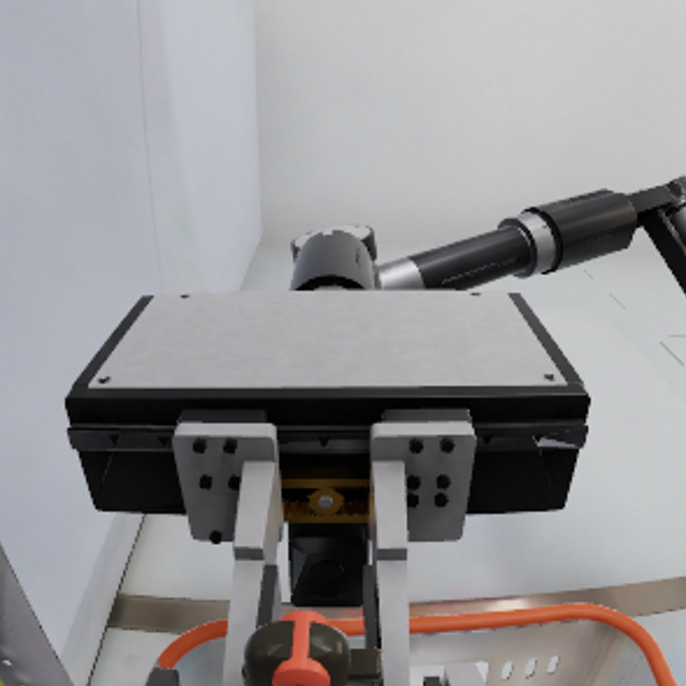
What distance separates the white basket located at 587,656 from the camera in m? Number only.
0.367

Pixel 166,340 is how far from the camera in m? Number only.
0.195

Ranking pixel 498,387 and pixel 424,266 by distance from the camera, which comes out farther?
pixel 424,266

